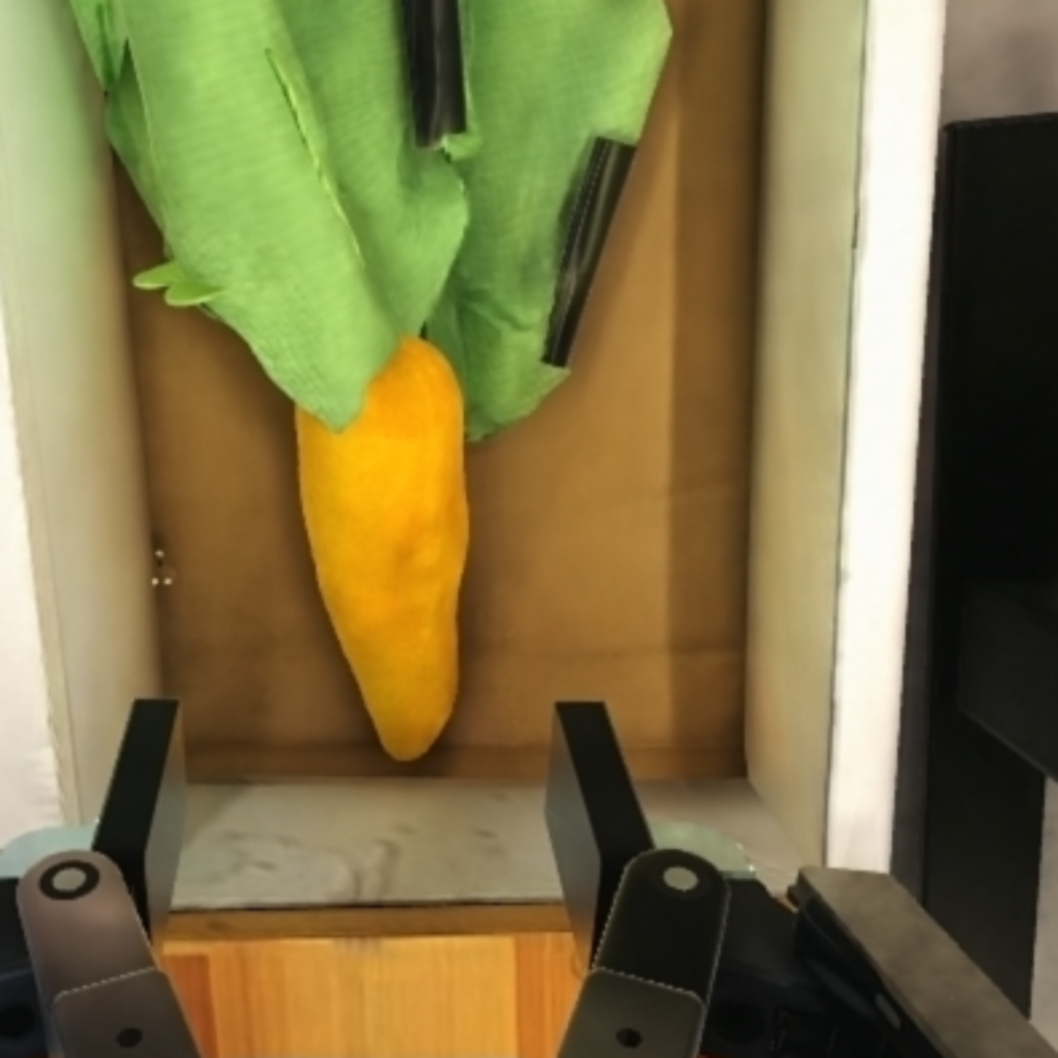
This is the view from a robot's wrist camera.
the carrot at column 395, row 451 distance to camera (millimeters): 257
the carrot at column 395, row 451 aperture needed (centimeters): 3
